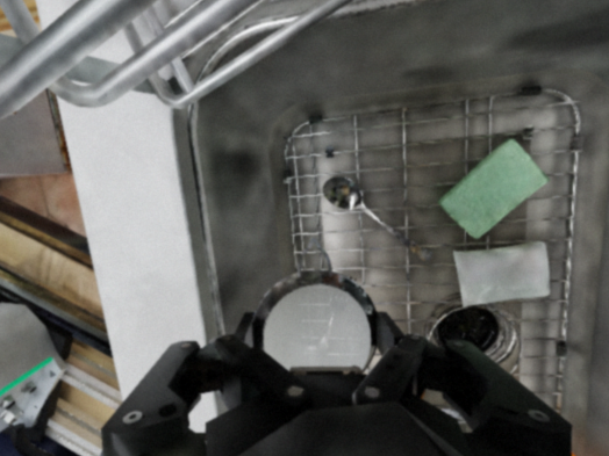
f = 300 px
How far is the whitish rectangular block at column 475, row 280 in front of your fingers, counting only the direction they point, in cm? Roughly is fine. Roughly 18 centimeters ahead of the tips.
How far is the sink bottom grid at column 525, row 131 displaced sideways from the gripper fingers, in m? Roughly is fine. Around 0.26 meters right.
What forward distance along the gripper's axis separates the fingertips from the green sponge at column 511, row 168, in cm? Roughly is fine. The green sponge at column 511, row 168: 17 centimeters.
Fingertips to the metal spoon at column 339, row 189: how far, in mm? It's 235 millimeters.
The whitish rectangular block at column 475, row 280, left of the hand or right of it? I'd say right.
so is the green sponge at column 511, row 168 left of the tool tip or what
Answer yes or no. No.
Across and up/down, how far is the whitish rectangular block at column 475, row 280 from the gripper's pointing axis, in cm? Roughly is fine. Move 22 centimeters right and 2 centimeters down.
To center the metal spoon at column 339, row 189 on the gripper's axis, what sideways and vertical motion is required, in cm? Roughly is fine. The gripper should go 5 centimeters right and 10 centimeters up.
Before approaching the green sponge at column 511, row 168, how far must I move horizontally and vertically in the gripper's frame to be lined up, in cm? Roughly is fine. It's 25 centimeters right and 12 centimeters up.
